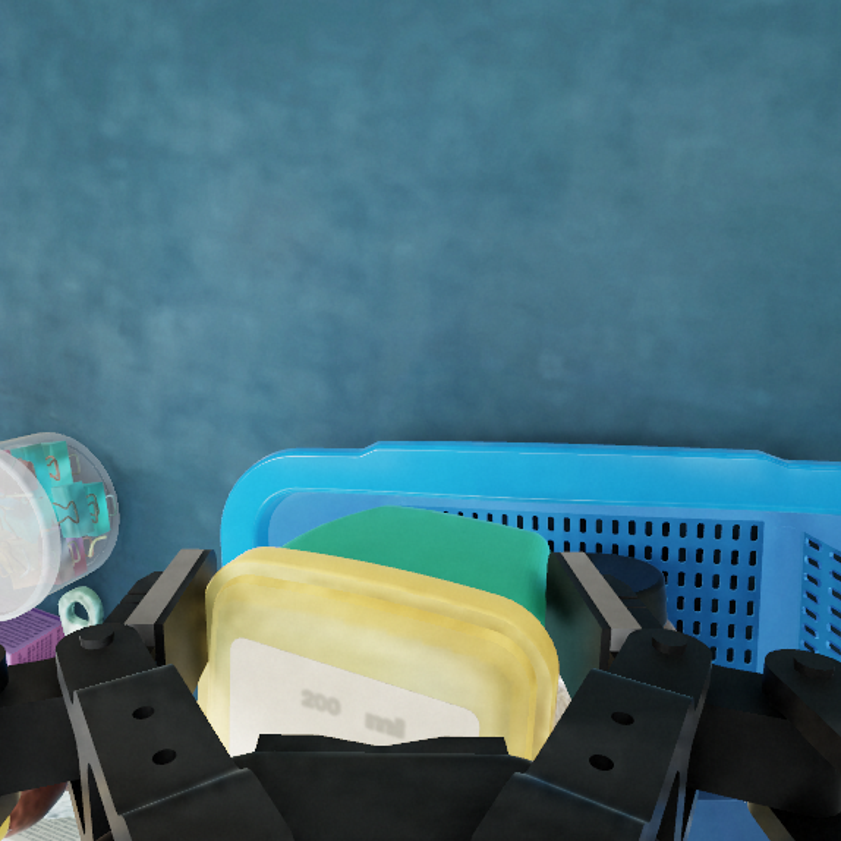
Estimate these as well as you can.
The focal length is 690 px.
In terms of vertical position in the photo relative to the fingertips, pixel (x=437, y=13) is further up.
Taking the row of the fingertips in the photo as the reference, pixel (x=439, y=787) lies below it.
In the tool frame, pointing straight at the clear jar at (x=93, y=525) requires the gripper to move down.
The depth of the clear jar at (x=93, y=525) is 40.5 cm.
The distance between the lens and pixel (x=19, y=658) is 41.7 cm.
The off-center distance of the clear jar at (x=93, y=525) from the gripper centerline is 17.0 cm to the left.
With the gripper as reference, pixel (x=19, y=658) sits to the left.
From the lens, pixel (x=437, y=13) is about 32.3 cm away.
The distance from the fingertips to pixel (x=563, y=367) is 20.9 cm.
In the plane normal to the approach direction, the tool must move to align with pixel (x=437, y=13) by 2.6 cm to the right and 19.3 cm up.
